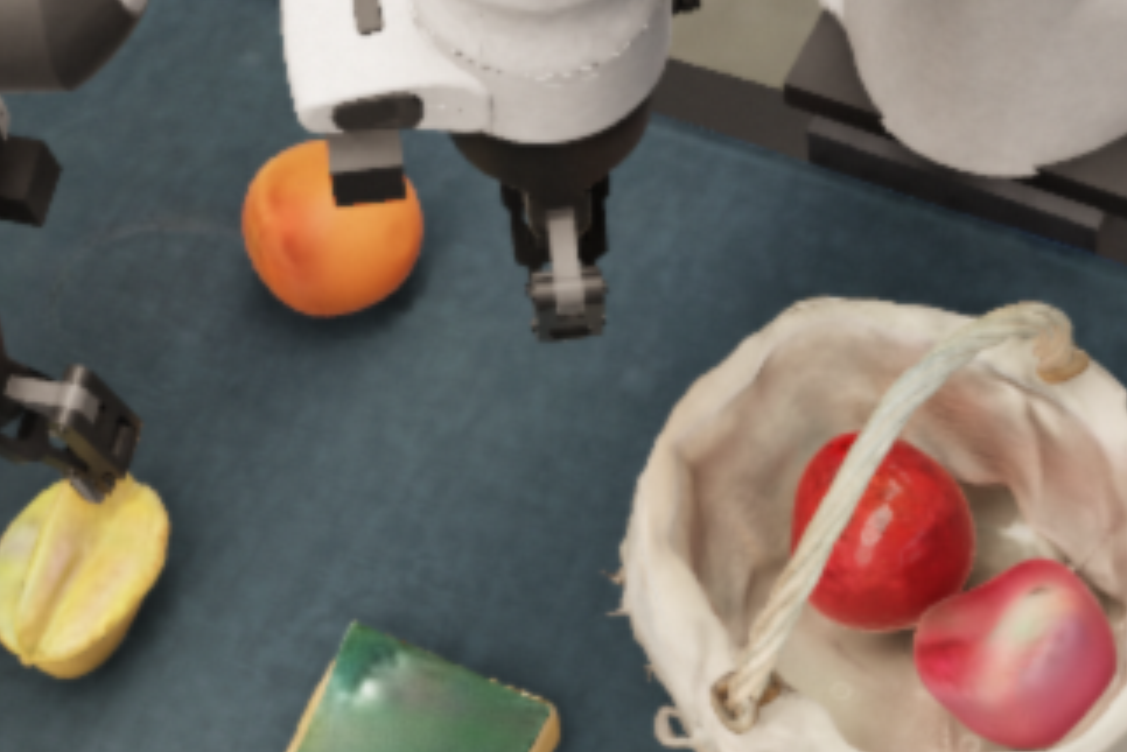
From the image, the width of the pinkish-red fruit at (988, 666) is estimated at 0.07 m.
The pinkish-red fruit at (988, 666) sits 1.65 m from the camera.
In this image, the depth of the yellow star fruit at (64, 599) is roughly 1.76 m.
